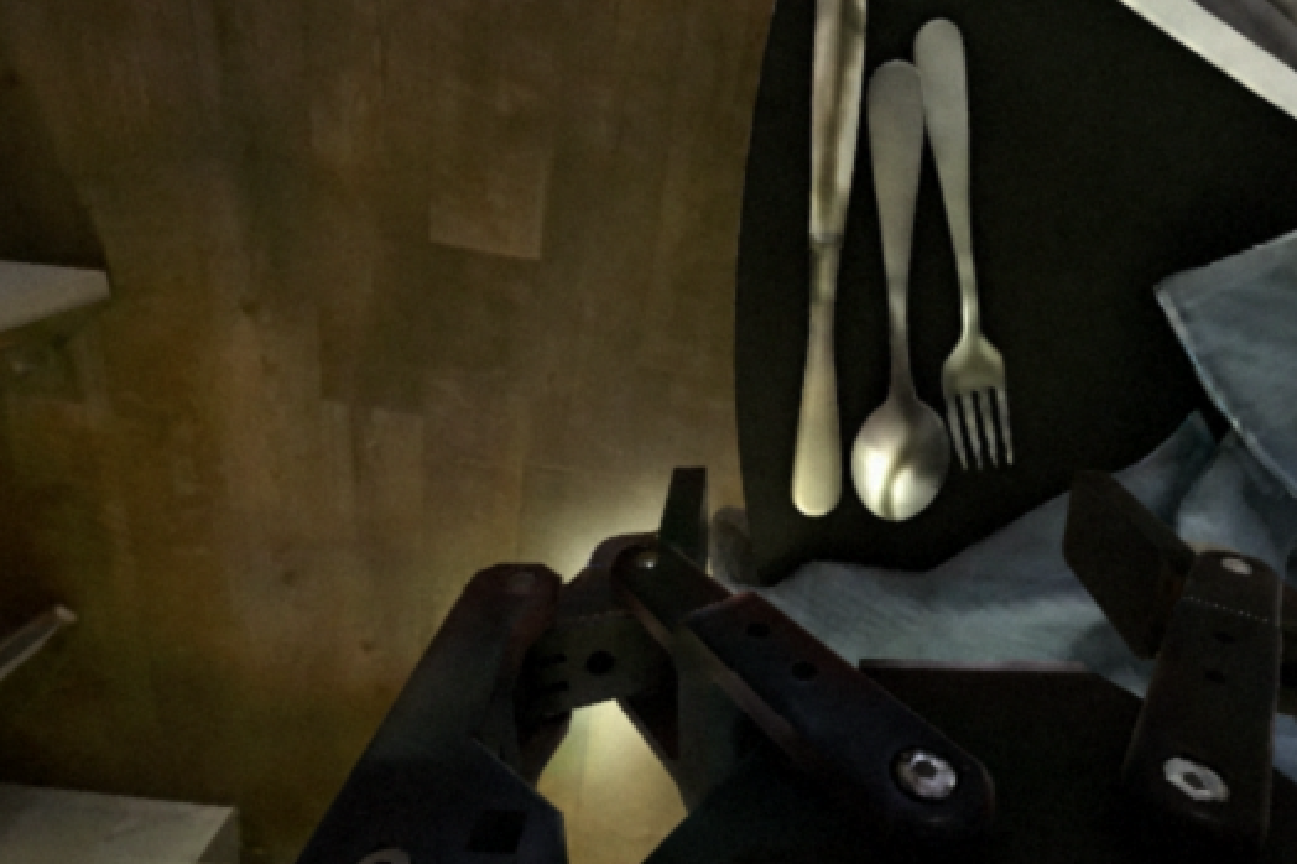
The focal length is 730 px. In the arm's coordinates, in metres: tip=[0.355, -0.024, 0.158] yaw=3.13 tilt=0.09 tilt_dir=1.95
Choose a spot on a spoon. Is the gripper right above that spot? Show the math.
Spoon: at (892, 441)
Spot straight below the gripper: (823, 340)
Offset right in the picture: about 0.026 m
Offset up in the picture: about -0.036 m
Picture right, in the arm's axes = (cos(yaw), sin(yaw)) = (cos(3.13), sin(3.13)) = (-1.000, 0.012)
Picture up, in the arm's axes = (-sin(yaw), cos(yaw)) = (-0.012, -1.000)
Move = offset right * picture right + offset up * picture up = 0.026 * (-1.000, 0.012) + (-0.036) * (-0.012, -1.000) = (-0.026, 0.036) m
New position = tip + move = (0.355, -0.024) + (-0.026, 0.036) = (0.329, 0.012) m
Distance to move = sqrt((-0.026)^2 + 0.036^2) = 0.044 m
Lined up (within 0.02 m)? 0.044 >= 0.02, so no
